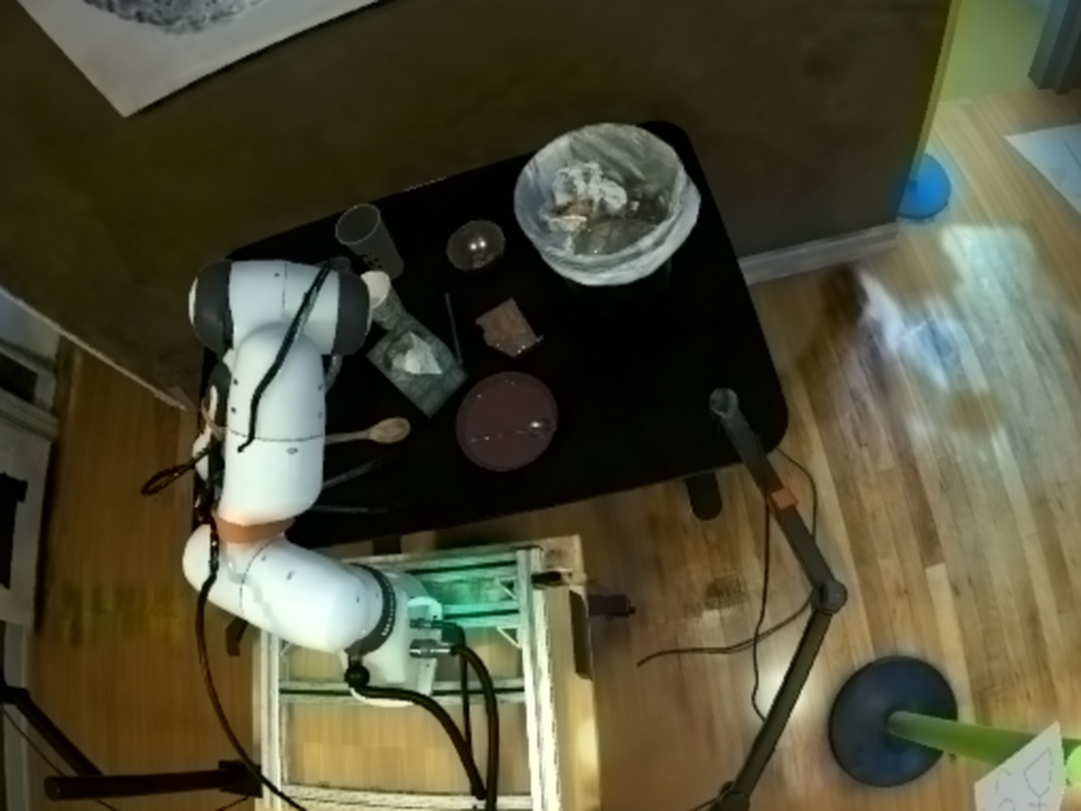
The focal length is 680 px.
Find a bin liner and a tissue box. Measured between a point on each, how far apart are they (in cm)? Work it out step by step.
Bin liner: pixel (648, 175), depth ~ 111.5 cm
Tissue box: pixel (425, 385), depth ~ 119.4 cm
Difference in the image plane ~ 52.8 cm
Depth difference = 119.4 - 111.5 = 7.9 cm
Distance = sqrt(difference in the image plane**2 + depth difference**2) = sqrt(52.8**2 + 7.9**2) = 53.4 cm
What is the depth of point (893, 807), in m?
1.253
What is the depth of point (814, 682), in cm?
146.8
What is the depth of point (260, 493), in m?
0.668
